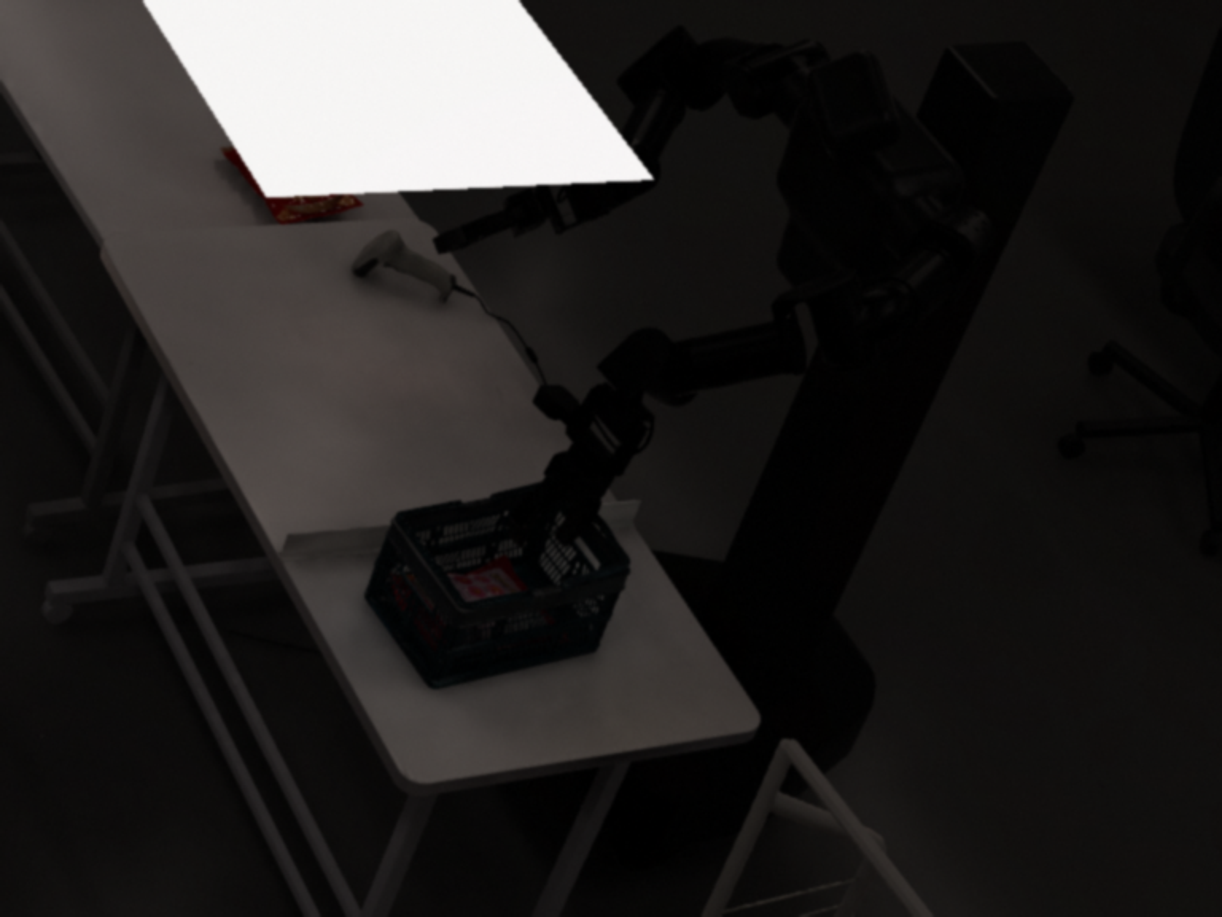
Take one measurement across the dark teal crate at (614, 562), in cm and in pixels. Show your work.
Real size ≈ 36.9 cm
Opposite edges: (373, 610), (624, 552)
Size in the image = √((624 − 373)² + (610 − 552)²) = 258 px
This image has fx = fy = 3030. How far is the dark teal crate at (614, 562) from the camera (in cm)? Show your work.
Distance from the camera = focal length × real size / size in the image = 3030 × 36.9 / 258 = 433.4 cm
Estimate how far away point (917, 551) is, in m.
6.150
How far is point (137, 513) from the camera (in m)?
5.113
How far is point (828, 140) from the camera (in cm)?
438.6
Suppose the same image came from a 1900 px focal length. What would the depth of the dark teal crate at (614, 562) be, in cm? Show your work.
Distance from the camera = focal length × real size / size in the image = 1900 × 36.9 / 258 = 271.7 cm
